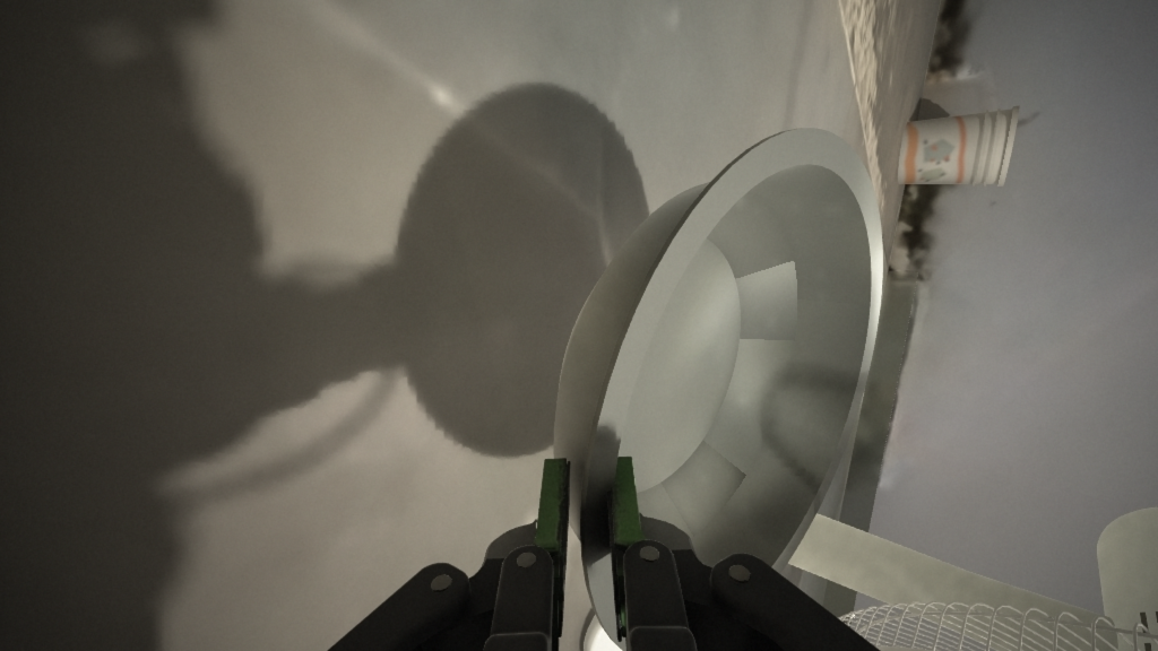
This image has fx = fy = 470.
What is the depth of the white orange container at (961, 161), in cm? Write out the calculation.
Physical span ≈ 20.9 cm
Edges: (958, 115), (958, 184)
Apparent span = 184 - 115 = 69 px
Distance = focal length × physical span / apparent span = 470 × 20.9 / 69 = 142.4 cm
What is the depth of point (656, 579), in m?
0.10
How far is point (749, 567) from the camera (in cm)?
10.3
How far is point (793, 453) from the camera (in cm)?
27.7
